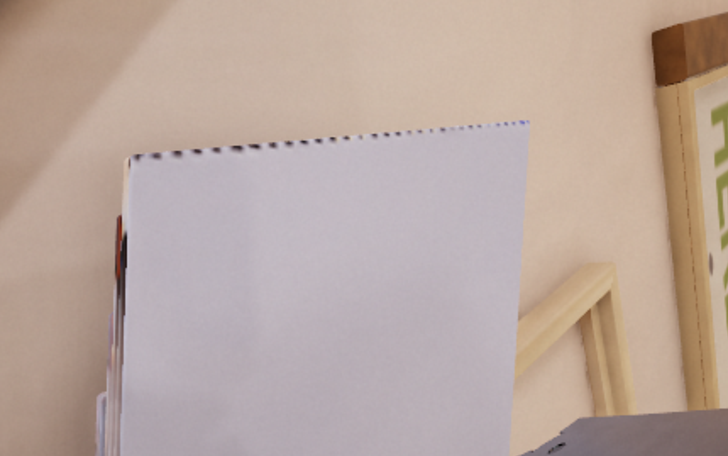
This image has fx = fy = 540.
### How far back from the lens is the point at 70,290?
about 11.8cm

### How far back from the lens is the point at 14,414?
about 10.5cm

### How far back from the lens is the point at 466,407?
about 16.1cm

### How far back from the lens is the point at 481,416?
about 16.7cm

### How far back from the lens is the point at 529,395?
about 26.8cm

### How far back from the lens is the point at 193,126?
about 14.7cm

